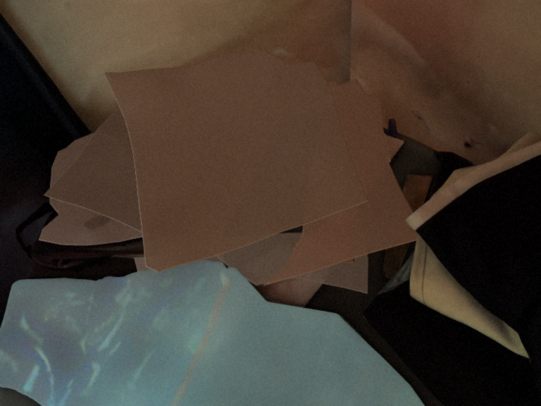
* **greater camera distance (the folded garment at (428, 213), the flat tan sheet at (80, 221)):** the flat tan sheet
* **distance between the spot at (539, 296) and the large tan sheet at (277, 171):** 12.6 inches
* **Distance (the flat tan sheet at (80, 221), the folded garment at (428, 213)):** 17.0 inches
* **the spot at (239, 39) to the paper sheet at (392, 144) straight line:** 12.9 inches
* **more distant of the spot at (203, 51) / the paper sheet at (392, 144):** the spot at (203, 51)
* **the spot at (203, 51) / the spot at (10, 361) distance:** 20.6 inches
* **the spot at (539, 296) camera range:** 15.0 inches
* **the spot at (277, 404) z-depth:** 19.8 inches
